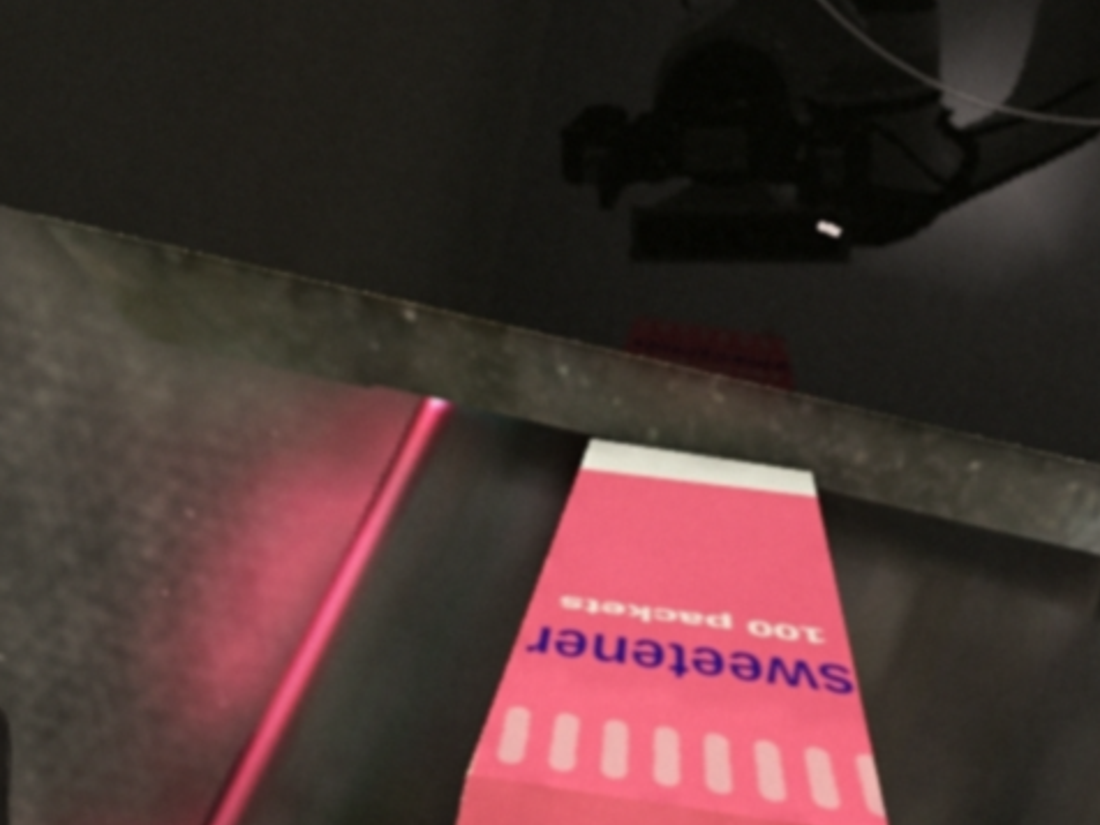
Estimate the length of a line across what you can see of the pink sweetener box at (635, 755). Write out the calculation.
Real size ≈ 6.1 cm
Endpoints: (487, 721), (885, 814)
Apparent size = √((885 - 487)² + (814 - 721)²) = 409 px
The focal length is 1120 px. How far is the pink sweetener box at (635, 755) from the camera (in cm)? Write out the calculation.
Distance from the camera = focal length · real size / apparent size = 1120 · 6.1 / 409 = 16.7 cm
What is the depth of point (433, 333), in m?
0.304
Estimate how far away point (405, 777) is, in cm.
33.2
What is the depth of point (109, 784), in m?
0.337
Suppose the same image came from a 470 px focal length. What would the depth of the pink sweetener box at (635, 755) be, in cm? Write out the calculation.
Distance from the camera = focal length · real size / apparent size = 470 · 6.1 / 409 = 7.0 cm
